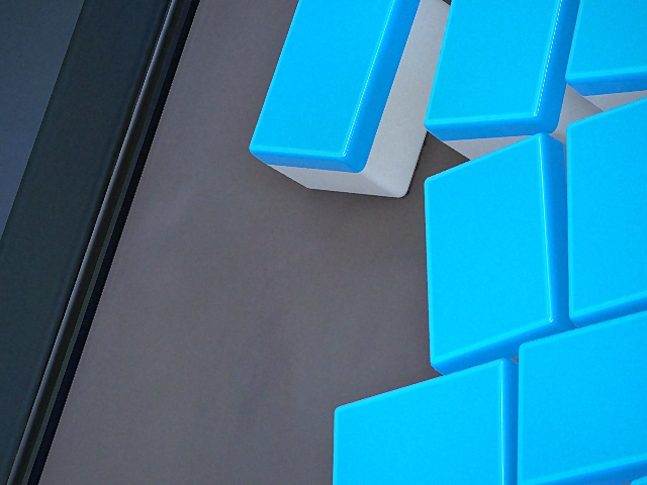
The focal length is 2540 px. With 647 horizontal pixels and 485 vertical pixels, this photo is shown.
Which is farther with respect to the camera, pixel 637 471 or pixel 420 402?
pixel 420 402

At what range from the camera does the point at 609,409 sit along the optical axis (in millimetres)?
544

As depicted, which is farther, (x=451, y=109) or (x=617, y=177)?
(x=451, y=109)

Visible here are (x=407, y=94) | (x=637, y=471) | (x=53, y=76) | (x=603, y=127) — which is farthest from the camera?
(x=53, y=76)

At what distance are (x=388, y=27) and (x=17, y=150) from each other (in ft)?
1.97

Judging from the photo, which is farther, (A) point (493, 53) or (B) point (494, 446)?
(A) point (493, 53)

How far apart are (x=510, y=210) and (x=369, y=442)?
62mm

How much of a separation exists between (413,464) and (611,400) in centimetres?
5.3

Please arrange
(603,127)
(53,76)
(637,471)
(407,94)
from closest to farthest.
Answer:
(637,471) < (603,127) < (407,94) < (53,76)

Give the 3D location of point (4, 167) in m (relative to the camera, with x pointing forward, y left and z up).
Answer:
(1.211, 0.152, 0.036)

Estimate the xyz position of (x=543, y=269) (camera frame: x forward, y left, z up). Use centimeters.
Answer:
(57.1, -4.9, -0.6)

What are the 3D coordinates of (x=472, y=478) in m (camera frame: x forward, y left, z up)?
(0.562, -0.033, -0.052)

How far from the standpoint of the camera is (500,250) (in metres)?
0.58

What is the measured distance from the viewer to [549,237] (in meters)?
0.57

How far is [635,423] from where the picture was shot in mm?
539

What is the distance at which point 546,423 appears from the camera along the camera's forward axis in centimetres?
55.4

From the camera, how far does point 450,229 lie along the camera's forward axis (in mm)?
594

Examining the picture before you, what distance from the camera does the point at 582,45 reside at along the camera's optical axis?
58.8cm

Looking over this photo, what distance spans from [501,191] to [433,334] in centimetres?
3.7

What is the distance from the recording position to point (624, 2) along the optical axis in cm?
58.4

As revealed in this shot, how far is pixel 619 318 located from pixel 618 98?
0.204 feet

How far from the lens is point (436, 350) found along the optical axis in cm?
58.3

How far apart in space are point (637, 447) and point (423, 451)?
0.06m
